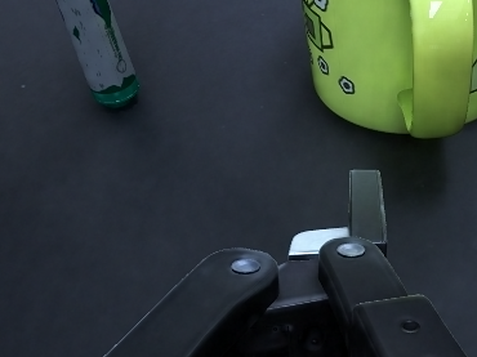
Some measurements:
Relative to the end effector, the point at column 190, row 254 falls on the left.
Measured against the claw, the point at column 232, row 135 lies left.
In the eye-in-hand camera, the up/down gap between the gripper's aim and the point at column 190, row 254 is 4 cm down.
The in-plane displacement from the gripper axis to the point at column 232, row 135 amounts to 7 cm left and 2 cm down.
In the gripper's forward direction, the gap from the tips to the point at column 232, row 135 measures 11 cm.
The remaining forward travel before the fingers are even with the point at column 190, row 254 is 5 cm.
